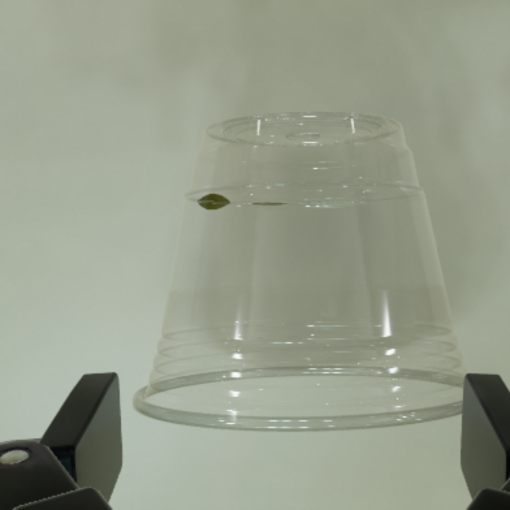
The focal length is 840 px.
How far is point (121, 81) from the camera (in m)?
0.258
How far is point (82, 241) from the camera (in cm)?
27.0
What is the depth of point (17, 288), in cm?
27.3
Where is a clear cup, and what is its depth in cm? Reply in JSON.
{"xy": [331, 253], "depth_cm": 19.7}
